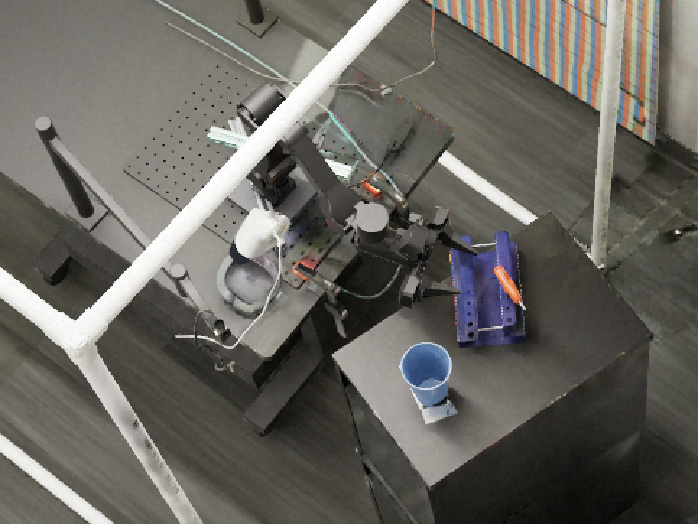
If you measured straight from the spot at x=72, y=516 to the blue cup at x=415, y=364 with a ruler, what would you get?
4.5 feet
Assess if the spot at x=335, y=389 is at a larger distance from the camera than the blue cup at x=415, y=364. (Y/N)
Y
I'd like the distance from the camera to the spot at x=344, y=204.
11.8 feet
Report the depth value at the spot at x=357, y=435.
13.2 feet
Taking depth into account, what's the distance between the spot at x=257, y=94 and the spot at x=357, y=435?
2.7 feet
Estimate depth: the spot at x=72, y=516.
15.3 feet
